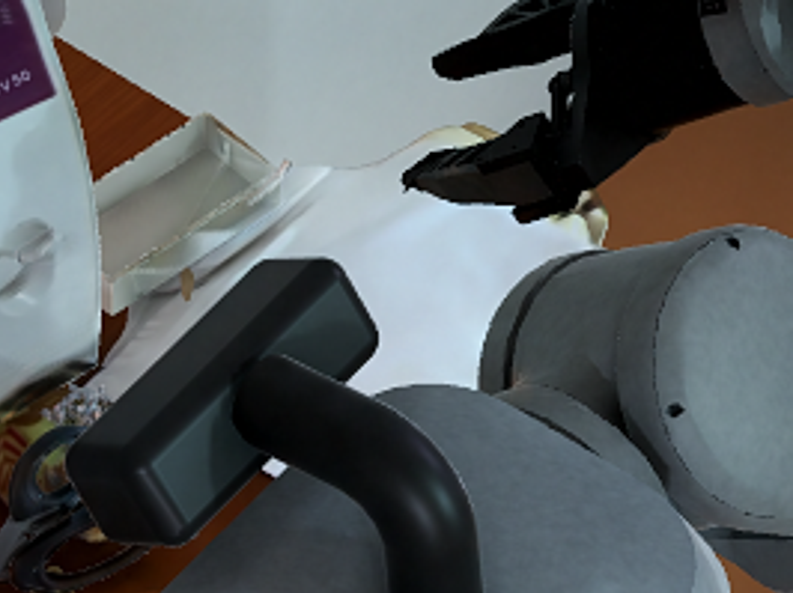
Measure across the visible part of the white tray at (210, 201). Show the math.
True size ≈ 6.6 cm
Edge pixels: (141, 152), (208, 253)
Size in pixels = √((208 − 141)² + (253 − 152)²) = 121 px
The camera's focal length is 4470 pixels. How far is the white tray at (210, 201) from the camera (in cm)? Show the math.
Distance = focal length × true size ÷ size in pixels = 4470 × 6.6 ÷ 121 = 243.8 cm
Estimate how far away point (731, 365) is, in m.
1.681
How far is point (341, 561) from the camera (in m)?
1.587
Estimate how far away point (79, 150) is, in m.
2.163
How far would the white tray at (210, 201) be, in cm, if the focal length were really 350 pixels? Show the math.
Distance = focal length × true size ÷ size in pixels = 350 × 6.6 ÷ 121 = 19.1 cm
